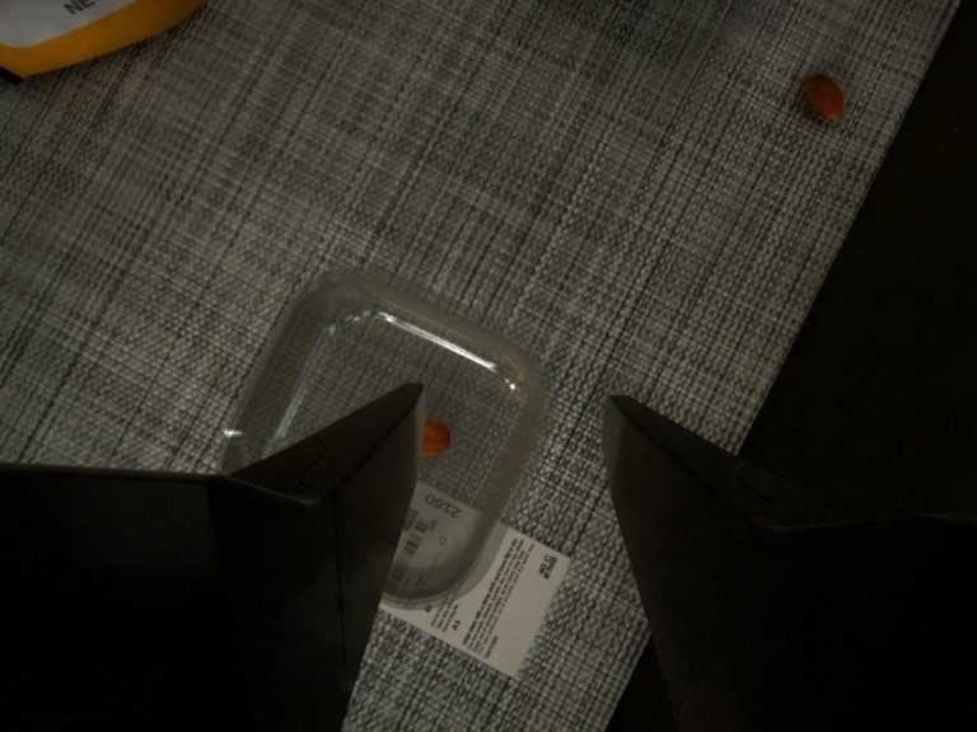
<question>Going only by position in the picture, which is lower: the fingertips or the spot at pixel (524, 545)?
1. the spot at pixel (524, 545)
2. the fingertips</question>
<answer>1</answer>
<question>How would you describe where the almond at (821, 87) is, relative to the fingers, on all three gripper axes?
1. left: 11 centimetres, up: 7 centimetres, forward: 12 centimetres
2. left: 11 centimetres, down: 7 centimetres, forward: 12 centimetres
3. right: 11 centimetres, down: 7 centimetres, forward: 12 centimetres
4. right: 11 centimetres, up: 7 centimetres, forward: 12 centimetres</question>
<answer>4</answer>
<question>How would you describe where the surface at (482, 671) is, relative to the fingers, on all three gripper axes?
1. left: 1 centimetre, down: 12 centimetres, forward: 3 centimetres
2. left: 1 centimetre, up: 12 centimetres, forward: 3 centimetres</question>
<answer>1</answer>
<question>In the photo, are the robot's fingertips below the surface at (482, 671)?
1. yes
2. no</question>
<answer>2</answer>
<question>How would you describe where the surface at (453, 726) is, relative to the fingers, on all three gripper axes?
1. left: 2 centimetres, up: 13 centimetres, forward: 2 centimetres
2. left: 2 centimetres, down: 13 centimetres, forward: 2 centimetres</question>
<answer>2</answer>
